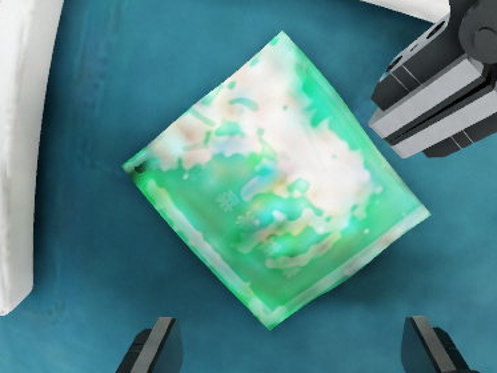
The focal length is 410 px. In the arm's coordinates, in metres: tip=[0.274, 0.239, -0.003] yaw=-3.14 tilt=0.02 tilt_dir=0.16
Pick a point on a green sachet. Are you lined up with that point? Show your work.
Green sachet: at (271, 159)
Going straight down, the gripper lands at: (292, 302)
Error right in the image ≈ -0.008 m
Error up in the image ≈ 0.065 m
Image right, in the arm's axes = (cos(yaw), sin(yaw)) = (cos(-3.14), sin(-3.14)) = (-1.000, -0.002)
Image up, in the arm's axes = (-sin(yaw), cos(yaw)) = (0.002, -1.000)
Move = error right × image right + error up × image up = -0.008 × (-1.000, -0.002) + 0.065 × (0.002, -1.000) = (0.008, -0.065) m
Goal = tip + move = (0.274, 0.239) + (0.008, -0.065) = (0.282, 0.174) m
Length of the move = √(0.008² + (-0.065)²) = 0.065 m
Lined up (within 0.02 m)? 0.065 ≥ 0.02, so no
